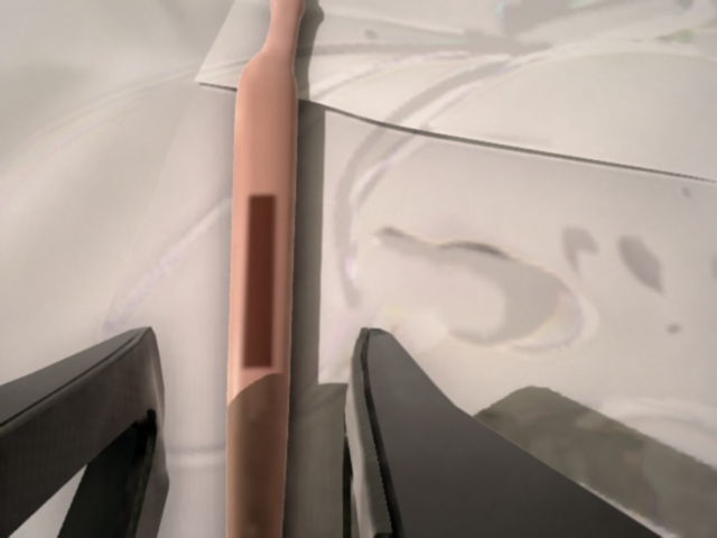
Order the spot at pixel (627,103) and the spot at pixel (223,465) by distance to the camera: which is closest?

the spot at pixel (223,465)

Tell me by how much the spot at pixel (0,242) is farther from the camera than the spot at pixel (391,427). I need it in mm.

72 mm

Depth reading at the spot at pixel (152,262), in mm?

135 mm

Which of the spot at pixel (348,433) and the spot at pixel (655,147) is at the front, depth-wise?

the spot at pixel (348,433)

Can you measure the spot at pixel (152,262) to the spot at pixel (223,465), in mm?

39 mm

